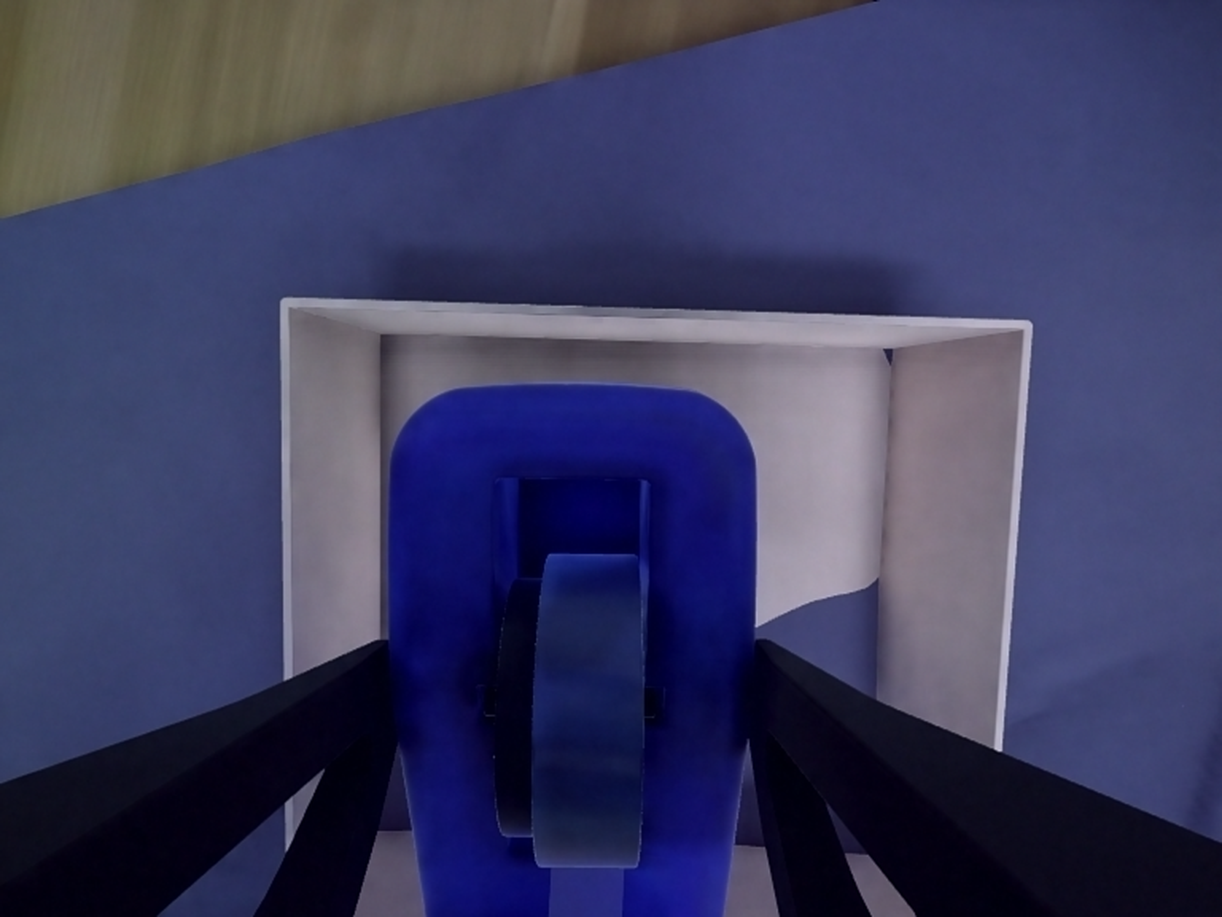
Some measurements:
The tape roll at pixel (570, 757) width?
2.4 cm wide.
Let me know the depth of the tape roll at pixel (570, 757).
I'd estimate 8.7 cm.
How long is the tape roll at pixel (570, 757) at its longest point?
It's about 3.8 cm long.
